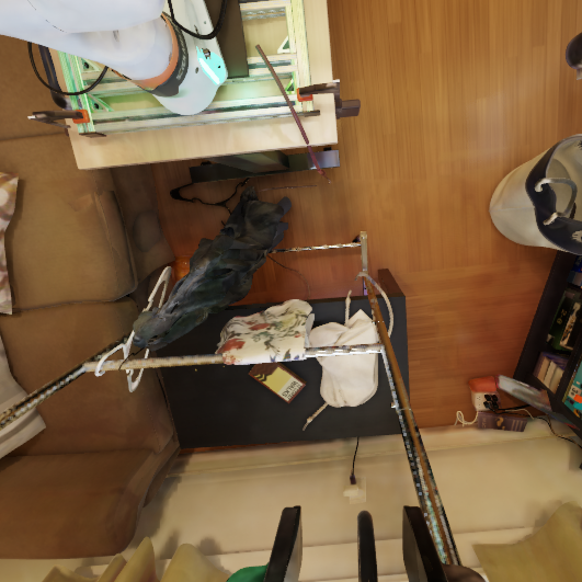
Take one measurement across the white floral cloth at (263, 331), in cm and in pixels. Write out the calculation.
Real size ≈ 25.0 cm
Edge pixels: (220, 335), (311, 328)
Apparent size = √((311 − 220)² + (335 − 328)²) = 91 px
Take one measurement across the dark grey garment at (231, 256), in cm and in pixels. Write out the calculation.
Real size ≈ 64.1 cm
Edge pixels: (156, 349), (275, 203)
Apparent size = √((275 − 156)² + (349 − 203)²) = 188 px
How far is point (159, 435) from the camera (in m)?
1.317
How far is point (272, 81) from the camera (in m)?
0.732
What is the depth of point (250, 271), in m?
1.181
